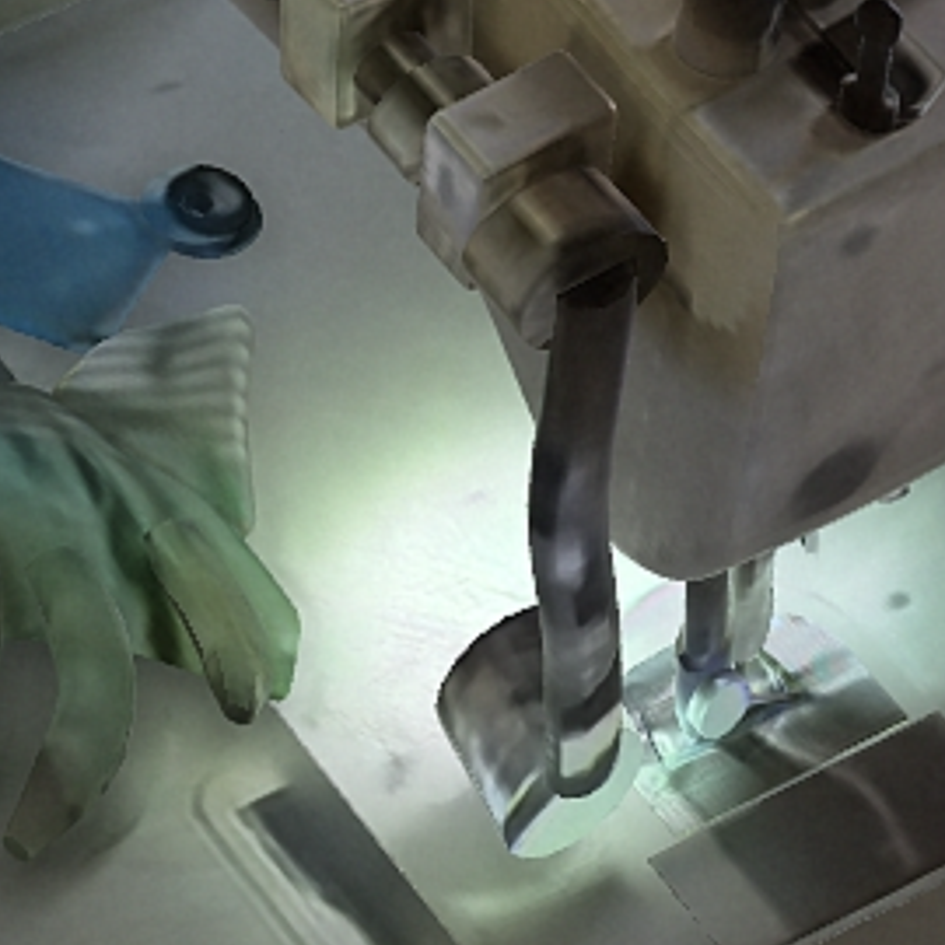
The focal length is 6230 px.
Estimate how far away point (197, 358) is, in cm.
145.6
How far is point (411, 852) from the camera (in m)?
1.38
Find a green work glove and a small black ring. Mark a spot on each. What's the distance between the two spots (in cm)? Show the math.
Green work glove: pixel (166, 505), depth ≈ 142.4 cm
Small black ring: pixel (187, 211), depth ≈ 150.4 cm
Offset in the image plane ≈ 6.8 cm
Depth offset = 150.4 - 142.4 = 8.0 cm
Total distance = √(offset in the image plane² + depth offset²) = √(6.8² + 8.0²) = 10.5 cm
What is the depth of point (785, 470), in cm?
128.0
